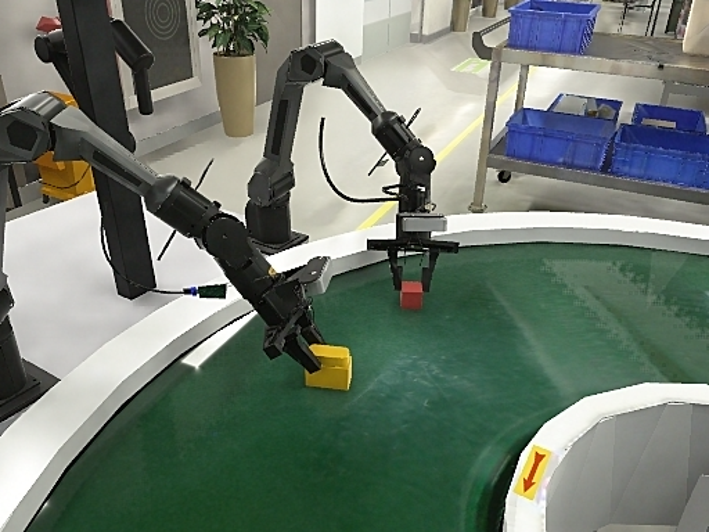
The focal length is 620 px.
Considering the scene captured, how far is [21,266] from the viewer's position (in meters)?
1.255

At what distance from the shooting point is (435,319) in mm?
1069

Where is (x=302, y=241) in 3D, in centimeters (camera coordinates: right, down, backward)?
(-11.2, -5.2, -134.6)

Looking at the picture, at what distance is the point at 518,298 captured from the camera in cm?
113.5

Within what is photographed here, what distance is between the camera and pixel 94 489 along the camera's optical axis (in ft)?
2.410

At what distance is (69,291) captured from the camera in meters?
1.167

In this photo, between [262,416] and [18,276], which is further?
[18,276]

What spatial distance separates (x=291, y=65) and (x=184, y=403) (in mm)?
603

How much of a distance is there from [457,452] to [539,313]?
38.1 centimetres

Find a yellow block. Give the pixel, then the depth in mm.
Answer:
(337, 366), 883 mm

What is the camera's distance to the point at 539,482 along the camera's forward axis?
70.9 centimetres

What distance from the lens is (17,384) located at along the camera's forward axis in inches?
34.48

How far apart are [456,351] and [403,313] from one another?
0.425 ft

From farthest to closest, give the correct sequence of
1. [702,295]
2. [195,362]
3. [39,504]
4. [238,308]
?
1. [702,295]
2. [238,308]
3. [195,362]
4. [39,504]

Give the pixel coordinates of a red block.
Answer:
(409, 297)

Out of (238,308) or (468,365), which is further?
(238,308)

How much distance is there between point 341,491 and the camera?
0.742 m

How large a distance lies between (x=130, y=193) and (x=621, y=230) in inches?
38.54

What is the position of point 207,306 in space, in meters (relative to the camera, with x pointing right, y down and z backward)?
(-0.239, 0.066, -1.010)
